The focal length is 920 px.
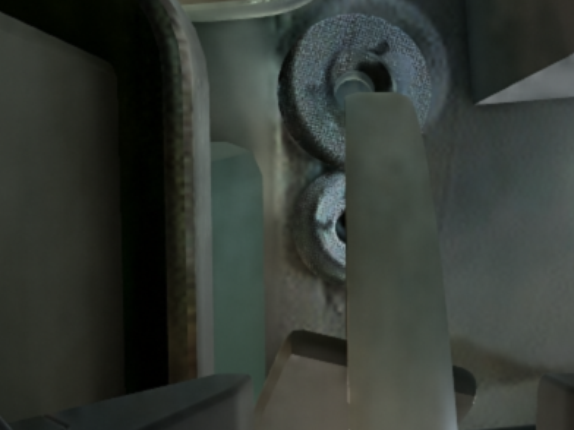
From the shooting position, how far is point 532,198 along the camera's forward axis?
846 mm

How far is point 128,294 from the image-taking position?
36.3cm

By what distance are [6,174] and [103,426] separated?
18.7 cm

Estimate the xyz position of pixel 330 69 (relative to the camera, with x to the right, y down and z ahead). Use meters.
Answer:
(0.036, -0.122, 0.779)

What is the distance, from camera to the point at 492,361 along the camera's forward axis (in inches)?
33.67

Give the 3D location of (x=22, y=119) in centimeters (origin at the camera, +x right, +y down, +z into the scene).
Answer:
(-7.1, -2.6, 25.5)

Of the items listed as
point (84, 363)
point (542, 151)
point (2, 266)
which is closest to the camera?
point (2, 266)

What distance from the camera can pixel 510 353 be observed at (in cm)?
85.4

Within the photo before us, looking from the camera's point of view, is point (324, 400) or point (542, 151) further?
point (542, 151)

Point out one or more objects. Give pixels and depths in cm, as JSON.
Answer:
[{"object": "thick grey metal disc", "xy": [315, 56], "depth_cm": 78.5}]

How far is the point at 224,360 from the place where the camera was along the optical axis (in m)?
0.653

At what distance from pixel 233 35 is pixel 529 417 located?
0.451 meters

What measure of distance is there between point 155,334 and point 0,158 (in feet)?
0.462

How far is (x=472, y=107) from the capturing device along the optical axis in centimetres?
84.5

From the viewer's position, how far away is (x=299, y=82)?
788mm

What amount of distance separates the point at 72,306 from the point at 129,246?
0.068 meters

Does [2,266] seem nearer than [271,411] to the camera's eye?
No

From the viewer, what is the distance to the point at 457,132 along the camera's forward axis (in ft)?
2.780
